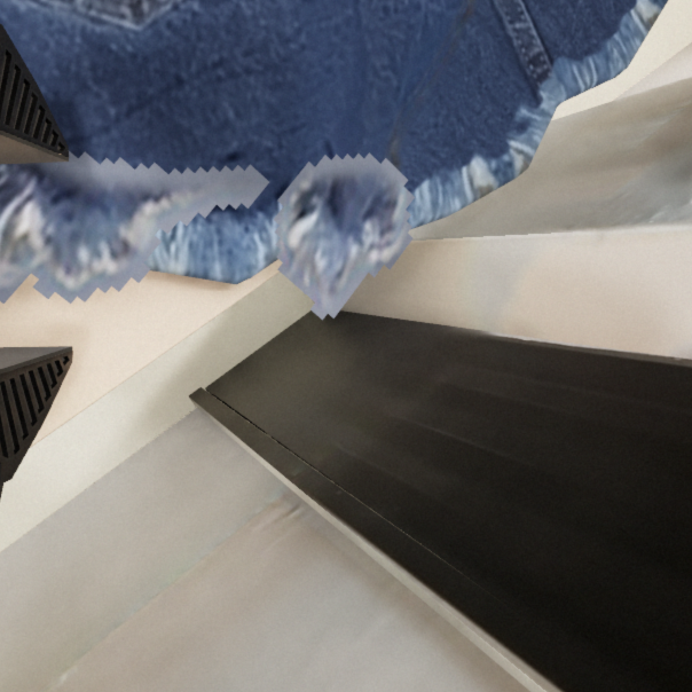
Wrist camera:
Along the viewing direction, how far away is point (203, 214)?
Answer: I'd estimate 22.6 cm.
Now determine: point (108, 139) or point (508, 598), which is farther from the camera?
Answer: Point (508, 598) is farther.
Relative to the camera, is point (567, 76) farther off than point (429, 427)? Answer yes or no.
Answer: no
